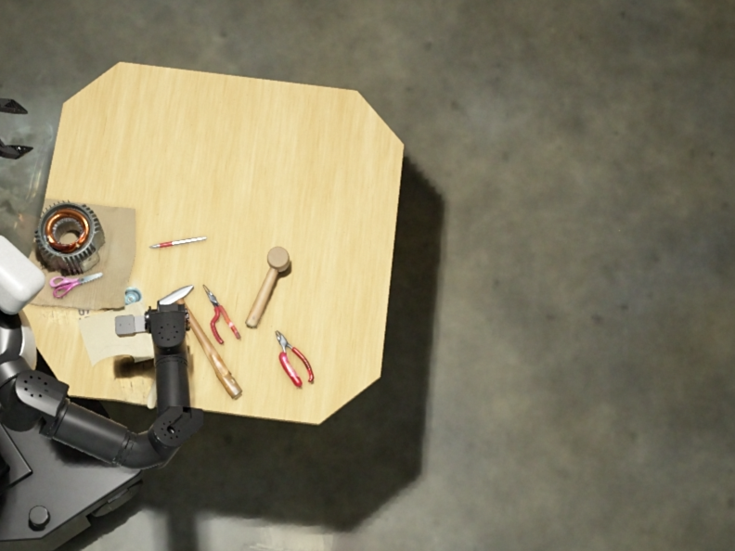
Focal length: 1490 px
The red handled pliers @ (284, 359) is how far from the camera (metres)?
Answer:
about 3.74 meters
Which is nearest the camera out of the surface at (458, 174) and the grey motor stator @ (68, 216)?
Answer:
the grey motor stator @ (68, 216)
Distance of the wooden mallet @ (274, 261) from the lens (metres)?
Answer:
about 3.76 meters
